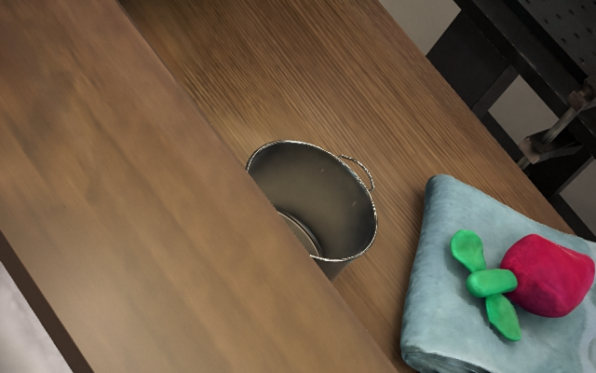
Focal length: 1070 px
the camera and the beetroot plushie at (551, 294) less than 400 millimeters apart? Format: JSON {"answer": false}
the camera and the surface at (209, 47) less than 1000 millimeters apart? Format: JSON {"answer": true}
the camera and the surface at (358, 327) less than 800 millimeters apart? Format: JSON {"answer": true}
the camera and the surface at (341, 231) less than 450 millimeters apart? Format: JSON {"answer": false}
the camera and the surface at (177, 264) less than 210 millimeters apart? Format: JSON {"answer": false}
